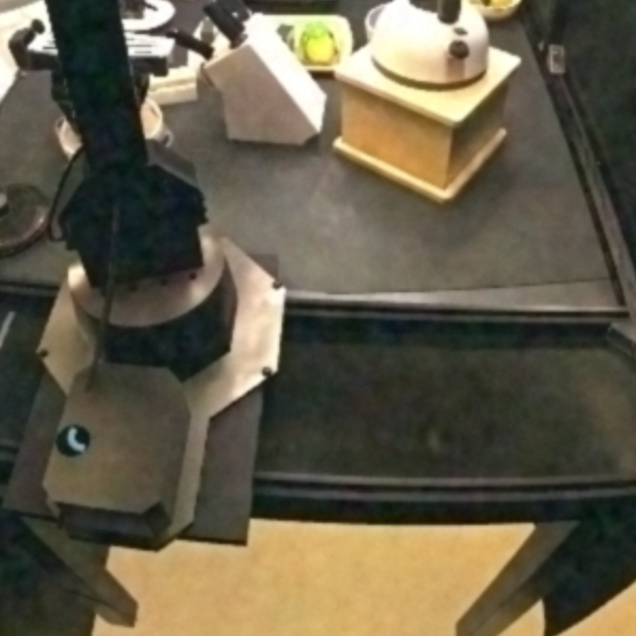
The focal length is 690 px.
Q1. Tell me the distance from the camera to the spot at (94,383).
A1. The distance between the lens and the spot at (94,383) is 48.5 cm.

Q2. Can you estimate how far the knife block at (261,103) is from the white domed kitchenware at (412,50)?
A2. From the white domed kitchenware at (412,50) to the knife block at (261,103) it is 18.4 cm.

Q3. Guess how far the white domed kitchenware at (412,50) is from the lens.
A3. Relative to the camera, the white domed kitchenware at (412,50) sits at a depth of 62.4 cm.

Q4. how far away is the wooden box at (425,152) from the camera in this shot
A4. The camera sees the wooden box at (425,152) at a depth of 68.3 cm.

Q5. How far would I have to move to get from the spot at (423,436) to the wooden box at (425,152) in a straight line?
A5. A string stretched from the spot at (423,436) to the wooden box at (425,152) would measure 29.5 cm.

